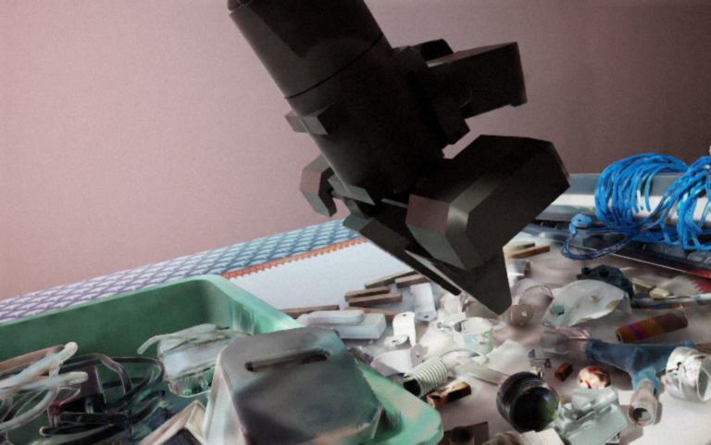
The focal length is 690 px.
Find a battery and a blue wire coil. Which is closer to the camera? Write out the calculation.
Battery: at (648, 328), depth ≈ 49.6 cm
Blue wire coil: at (648, 164), depth ≈ 62.9 cm
Comparison: 49.6 < 62.9
Closer: battery
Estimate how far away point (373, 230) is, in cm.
38.4
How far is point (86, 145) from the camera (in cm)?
208.2
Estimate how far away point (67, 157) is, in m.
2.067
